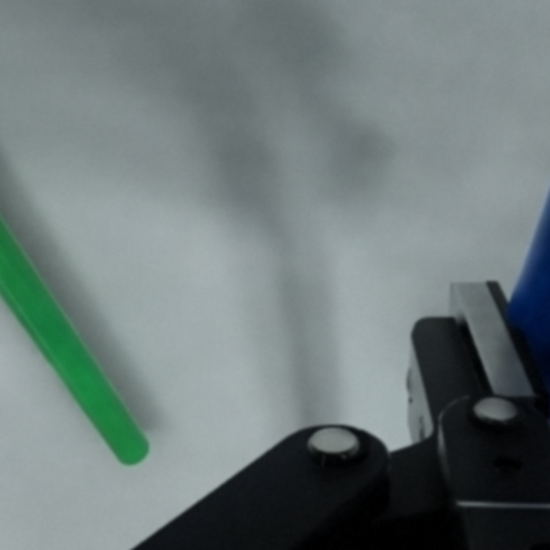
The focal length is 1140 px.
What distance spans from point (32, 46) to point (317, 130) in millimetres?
48

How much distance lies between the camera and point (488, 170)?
0.649 ft

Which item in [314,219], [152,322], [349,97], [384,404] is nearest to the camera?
[349,97]

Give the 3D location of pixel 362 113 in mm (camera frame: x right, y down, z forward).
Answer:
(14, -27, 186)

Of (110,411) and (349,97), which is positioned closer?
(349,97)

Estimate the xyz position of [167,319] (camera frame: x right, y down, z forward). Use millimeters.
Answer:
(-22, 9, 231)

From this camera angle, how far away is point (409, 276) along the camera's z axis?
222 mm

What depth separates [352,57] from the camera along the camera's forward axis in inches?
6.93

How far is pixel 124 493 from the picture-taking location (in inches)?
11.49

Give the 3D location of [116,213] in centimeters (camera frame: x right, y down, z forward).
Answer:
(-2.8, -1.1, 20.4)

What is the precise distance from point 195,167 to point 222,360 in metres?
0.06

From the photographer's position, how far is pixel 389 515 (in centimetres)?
11.7

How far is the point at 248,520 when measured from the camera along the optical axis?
4.28 inches

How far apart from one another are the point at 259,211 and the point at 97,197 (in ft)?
0.10

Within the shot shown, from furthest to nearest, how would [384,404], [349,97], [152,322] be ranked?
1. [384,404]
2. [152,322]
3. [349,97]

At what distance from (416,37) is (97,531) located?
186mm

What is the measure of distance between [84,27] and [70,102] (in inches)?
0.63

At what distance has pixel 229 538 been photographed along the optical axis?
0.11 metres

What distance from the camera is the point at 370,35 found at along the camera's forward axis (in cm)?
17.2

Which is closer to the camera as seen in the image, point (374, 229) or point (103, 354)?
point (374, 229)

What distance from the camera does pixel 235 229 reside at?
0.21 metres
